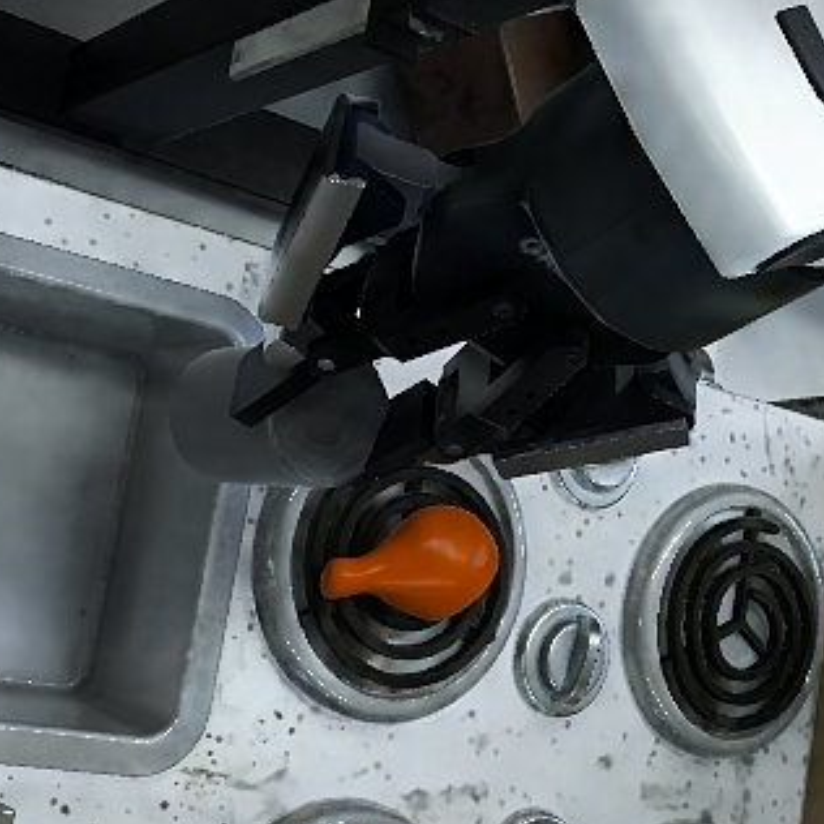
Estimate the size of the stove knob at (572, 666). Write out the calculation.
True size ≈ 3.6 cm
Endpoints: (564, 620), (579, 701)
Size in the image = √((579 - 564)² + (701 - 620)²) = 82 px
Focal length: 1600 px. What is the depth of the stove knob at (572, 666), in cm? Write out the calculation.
Depth = focal length × true size / size in the image = 1600 × 3.6 / 82 = 70.2 cm
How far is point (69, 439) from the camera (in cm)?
66.0
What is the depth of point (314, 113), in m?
1.316
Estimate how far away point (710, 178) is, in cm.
29.1
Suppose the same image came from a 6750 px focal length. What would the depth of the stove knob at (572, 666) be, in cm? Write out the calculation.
Depth = focal length × true size / size in the image = 6750 × 3.6 / 82 = 296.3 cm
